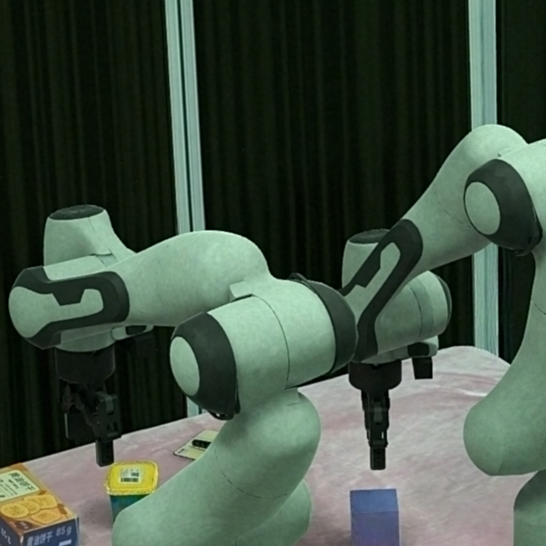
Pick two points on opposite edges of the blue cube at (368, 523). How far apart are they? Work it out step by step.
Physical size ≈ 6.9 cm
Edge pixels: (350, 524), (399, 523)
Apparent size = √((399 - 350)² + (524 - 523)²) = 49 px
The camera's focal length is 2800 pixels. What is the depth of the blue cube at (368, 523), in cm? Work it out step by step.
Distance from the camera = focal length · physical size / apparent size = 2800 · 6.9 / 49 = 394.3 cm
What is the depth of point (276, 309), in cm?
310.7
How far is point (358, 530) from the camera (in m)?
3.982
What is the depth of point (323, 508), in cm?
414.2
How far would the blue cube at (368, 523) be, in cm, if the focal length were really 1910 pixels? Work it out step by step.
Distance from the camera = focal length · physical size / apparent size = 1910 · 6.9 / 49 = 269.0 cm
